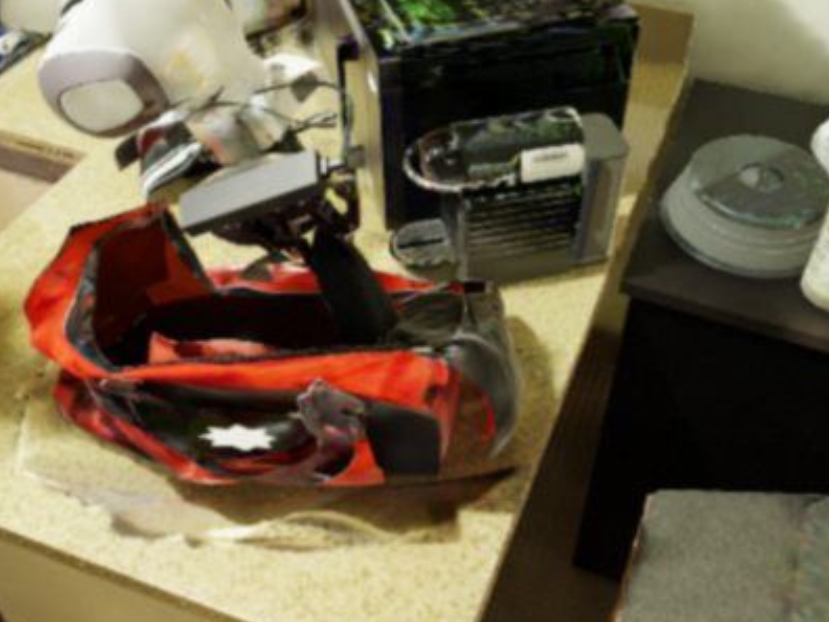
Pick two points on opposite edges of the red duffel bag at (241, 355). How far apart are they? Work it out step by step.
Real size ≈ 52.9 cm
Endpoints: (24, 301), (516, 424)
Size in pixels = √((516 - 24)² + (424 - 301)²) = 507 px
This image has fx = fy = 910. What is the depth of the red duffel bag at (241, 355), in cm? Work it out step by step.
Depth = focal length × real size / size in pixels = 910 × 52.9 / 507 = 94.9 cm
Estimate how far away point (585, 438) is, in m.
2.147
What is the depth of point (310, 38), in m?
1.678
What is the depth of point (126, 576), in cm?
95.5
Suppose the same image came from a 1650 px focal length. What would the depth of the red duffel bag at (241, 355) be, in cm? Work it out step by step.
Depth = focal length × real size / size in pixels = 1650 × 52.9 / 507 = 172.2 cm
